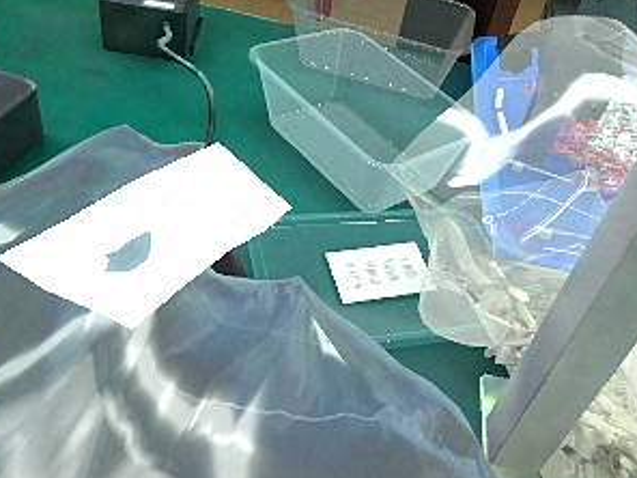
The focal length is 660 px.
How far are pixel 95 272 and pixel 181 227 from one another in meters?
0.033

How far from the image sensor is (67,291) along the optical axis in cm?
22.5

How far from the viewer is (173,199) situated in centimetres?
25.5

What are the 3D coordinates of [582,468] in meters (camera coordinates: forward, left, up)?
(0.312, -0.130, -0.112)

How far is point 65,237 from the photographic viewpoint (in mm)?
241

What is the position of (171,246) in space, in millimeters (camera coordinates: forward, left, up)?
(239, 50, -2)

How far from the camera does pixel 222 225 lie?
24.9 centimetres

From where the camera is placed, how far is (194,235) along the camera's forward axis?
0.793 feet

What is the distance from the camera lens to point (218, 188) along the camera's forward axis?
26.7 centimetres

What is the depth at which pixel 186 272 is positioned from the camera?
0.231 m

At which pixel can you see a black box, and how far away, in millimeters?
(145, 26), 576 millimeters

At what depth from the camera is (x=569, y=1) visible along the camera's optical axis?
41.4cm
